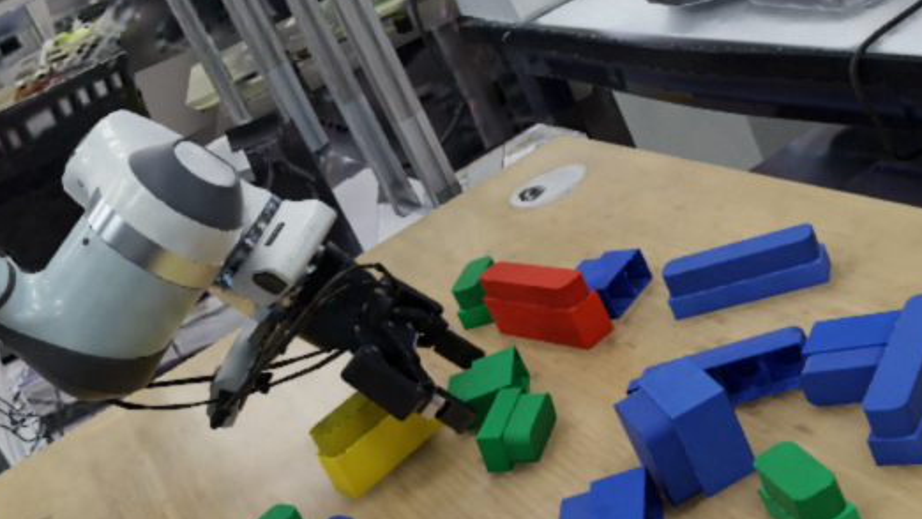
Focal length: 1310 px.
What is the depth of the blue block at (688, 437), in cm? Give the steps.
Real span ≈ 8.6 cm
Endpoints: (653, 374), (719, 492)
Apparent span = √((719 - 653)² + (492 - 374)²) = 135 px
Distance = focal length × real span / apparent span = 1310 × 8.6 / 135 = 83.5 cm
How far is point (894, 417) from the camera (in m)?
0.754
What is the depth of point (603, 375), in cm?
101.9
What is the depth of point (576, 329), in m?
1.060
